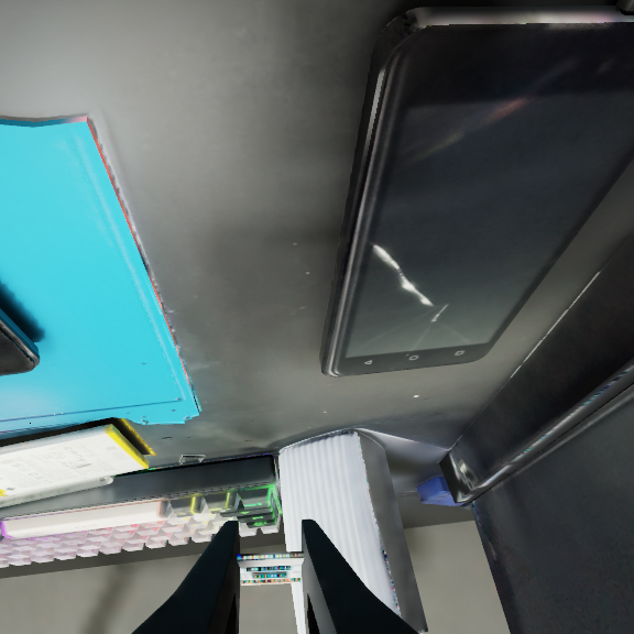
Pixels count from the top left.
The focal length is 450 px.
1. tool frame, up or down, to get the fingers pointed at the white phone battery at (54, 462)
down
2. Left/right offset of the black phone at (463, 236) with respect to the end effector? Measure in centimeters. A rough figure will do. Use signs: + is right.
+6
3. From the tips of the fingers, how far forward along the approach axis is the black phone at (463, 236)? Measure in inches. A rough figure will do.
2
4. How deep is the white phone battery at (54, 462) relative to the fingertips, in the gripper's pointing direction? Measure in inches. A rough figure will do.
5
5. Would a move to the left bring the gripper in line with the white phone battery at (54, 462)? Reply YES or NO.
YES
